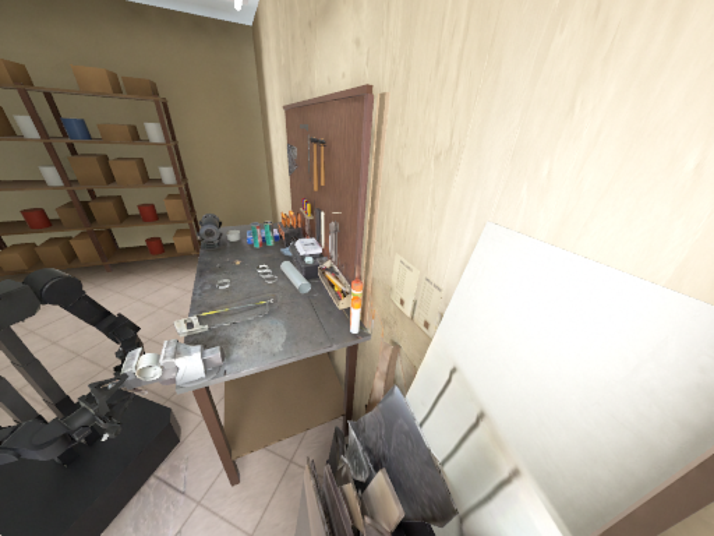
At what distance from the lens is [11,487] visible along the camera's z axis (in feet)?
3.70

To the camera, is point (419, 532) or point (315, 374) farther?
point (315, 374)

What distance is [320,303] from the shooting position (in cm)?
138.1

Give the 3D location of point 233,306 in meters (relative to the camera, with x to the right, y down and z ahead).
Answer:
(-0.651, 0.202, 1.317)

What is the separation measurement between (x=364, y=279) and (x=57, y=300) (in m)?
1.21

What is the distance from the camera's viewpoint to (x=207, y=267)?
5.411 feet

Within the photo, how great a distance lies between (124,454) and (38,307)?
2.841 feet

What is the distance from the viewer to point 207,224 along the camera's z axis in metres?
1.82

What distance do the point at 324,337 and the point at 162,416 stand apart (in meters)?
1.14

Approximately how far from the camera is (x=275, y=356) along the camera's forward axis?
1048 mm

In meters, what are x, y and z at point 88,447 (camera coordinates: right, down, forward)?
(-1.379, 0.920, 1.282)

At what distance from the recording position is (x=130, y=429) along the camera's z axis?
1367 mm

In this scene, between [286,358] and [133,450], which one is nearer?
[286,358]

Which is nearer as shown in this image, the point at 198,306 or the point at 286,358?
the point at 286,358

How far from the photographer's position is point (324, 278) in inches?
56.31

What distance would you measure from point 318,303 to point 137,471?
4.086ft

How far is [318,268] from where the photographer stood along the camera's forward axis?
152.2 centimetres
